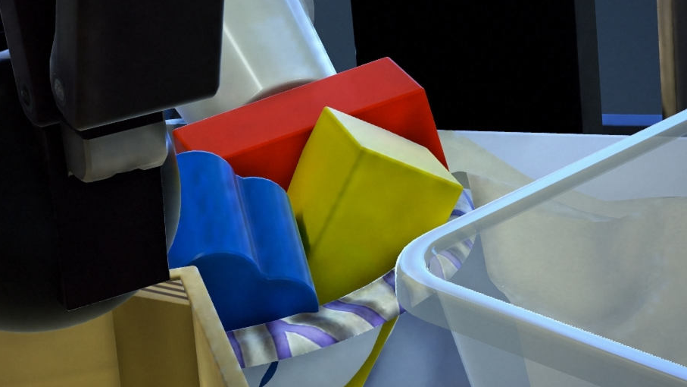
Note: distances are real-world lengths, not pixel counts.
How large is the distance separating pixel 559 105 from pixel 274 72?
0.264 metres

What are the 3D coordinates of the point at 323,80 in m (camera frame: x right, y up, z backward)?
(-0.005, 0.028, -0.781)

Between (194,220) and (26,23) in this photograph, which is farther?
(194,220)

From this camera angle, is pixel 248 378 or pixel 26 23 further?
pixel 248 378

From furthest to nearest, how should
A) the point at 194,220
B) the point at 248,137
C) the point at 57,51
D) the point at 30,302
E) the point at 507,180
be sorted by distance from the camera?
the point at 507,180, the point at 248,137, the point at 194,220, the point at 30,302, the point at 57,51

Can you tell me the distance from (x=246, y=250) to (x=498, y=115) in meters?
0.341

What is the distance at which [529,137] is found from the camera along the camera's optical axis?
0.906 metres

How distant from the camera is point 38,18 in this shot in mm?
548

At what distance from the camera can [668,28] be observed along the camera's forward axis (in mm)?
892

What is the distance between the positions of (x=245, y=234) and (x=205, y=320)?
0.174 feet

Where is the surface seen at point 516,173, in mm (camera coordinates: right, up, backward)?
(47, 5, -856)

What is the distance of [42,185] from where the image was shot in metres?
0.566

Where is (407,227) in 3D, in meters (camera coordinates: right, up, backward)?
(0.015, -0.008, -0.741)

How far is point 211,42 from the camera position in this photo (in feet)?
1.753

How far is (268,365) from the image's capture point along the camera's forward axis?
72.2cm

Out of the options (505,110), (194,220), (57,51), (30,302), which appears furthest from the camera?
(505,110)

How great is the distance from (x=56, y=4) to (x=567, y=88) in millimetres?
515

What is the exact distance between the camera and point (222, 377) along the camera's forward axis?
2.095 feet

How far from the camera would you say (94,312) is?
1.926ft

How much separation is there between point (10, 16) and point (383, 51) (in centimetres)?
49.1

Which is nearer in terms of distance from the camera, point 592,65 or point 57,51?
point 57,51

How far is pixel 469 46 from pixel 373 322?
0.324 m

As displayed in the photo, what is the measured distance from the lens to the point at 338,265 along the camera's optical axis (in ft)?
2.424
